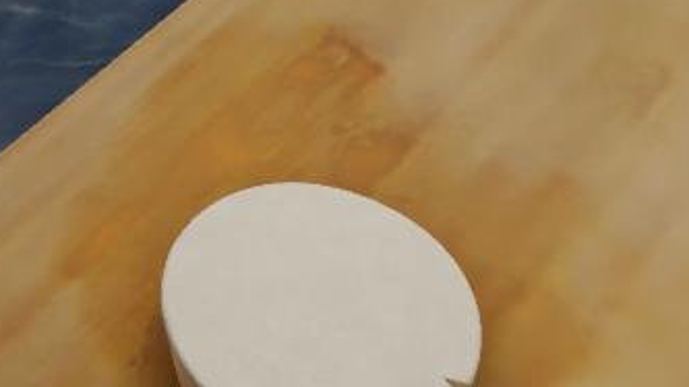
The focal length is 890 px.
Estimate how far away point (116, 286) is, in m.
0.197
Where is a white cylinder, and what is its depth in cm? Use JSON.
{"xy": [352, 344], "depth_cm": 16.8}
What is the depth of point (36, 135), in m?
0.219
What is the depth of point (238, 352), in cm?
16.7
